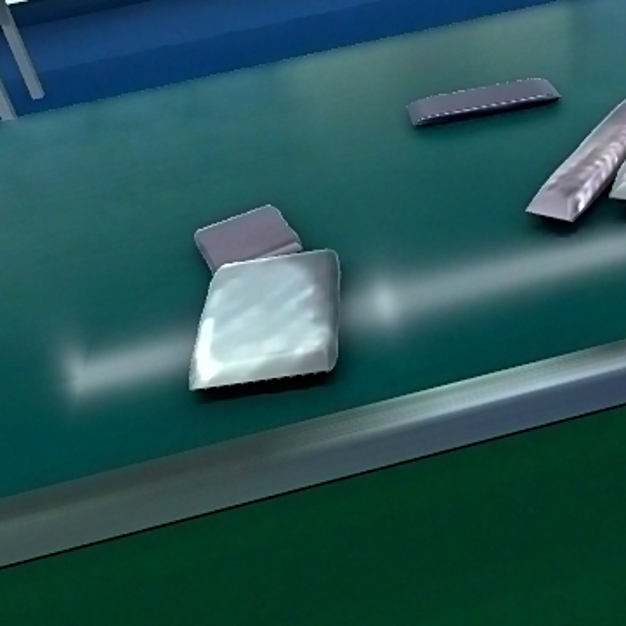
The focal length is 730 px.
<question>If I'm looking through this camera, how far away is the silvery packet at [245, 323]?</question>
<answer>That's 226 mm.</answer>
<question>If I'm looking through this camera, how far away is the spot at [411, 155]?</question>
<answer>That's 314 mm.</answer>
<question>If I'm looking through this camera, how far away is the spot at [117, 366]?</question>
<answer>That's 239 mm.</answer>
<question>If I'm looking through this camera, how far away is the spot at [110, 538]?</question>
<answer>That's 190 mm.</answer>
